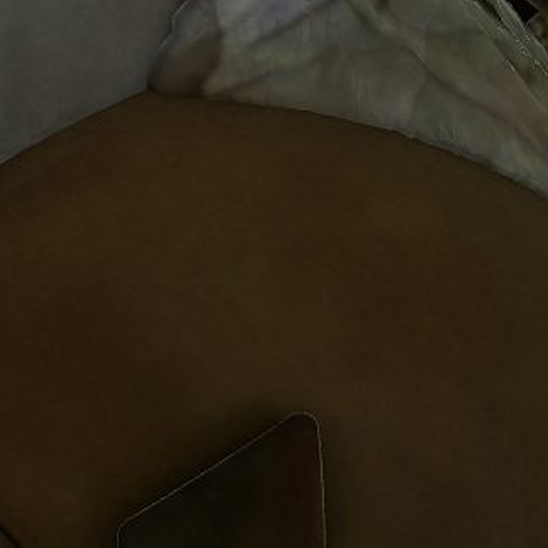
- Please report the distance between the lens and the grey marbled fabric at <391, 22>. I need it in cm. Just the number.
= 27.8
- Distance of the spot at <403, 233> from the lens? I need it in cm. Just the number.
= 20.3
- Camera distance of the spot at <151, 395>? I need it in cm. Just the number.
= 12.7
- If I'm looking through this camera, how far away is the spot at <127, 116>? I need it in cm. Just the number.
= 22.3
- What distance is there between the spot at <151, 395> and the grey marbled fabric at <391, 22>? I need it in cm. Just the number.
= 28.7
